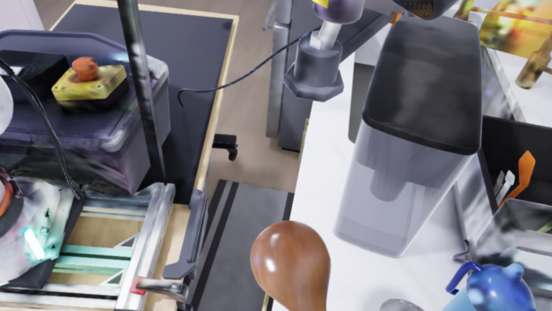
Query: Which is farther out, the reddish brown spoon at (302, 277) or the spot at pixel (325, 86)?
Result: The reddish brown spoon at (302, 277).
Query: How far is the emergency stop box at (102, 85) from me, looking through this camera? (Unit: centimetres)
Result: Approx. 72.7 cm.
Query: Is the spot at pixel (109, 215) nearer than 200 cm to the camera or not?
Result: Yes.
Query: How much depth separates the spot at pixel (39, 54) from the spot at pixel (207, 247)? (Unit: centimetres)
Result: Approx. 82.6 cm.
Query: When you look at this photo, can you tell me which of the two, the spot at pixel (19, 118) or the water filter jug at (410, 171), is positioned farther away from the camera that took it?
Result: The spot at pixel (19, 118).
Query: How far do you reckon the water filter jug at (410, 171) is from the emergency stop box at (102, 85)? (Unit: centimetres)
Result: Approx. 57.9 cm.
